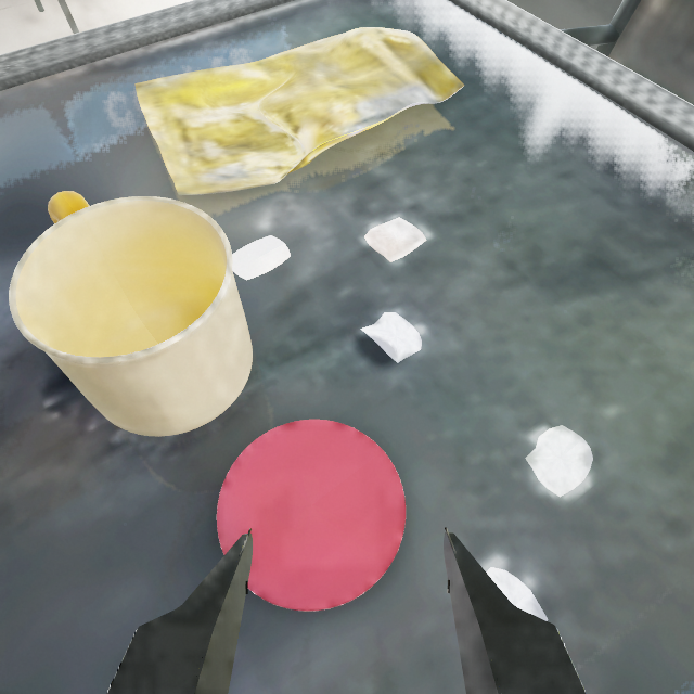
How far into the scene is the cream mug near (85, 300), counting from the camera?
A) 12.1 cm B) 26.7 cm C) 5.5 cm
-> B) 26.7 cm
What's the distance to the crumpled yellow sheet near (218, 119) from the camera position?
A) 19.0 cm B) 40.9 cm C) 88.5 cm
-> B) 40.9 cm
Point (397, 544) — depth?
A) 46.4 cm B) 23.8 cm
-> B) 23.8 cm
For point (45, 238) and point (681, 93), whose distance to the camera is larger?
A) point (681, 93) B) point (45, 238)
-> A) point (681, 93)
How far is point (63, 226) from me, looking through this camera?
A) 23.7 cm B) 43.1 cm C) 7.2 cm D) 13.0 cm
-> A) 23.7 cm
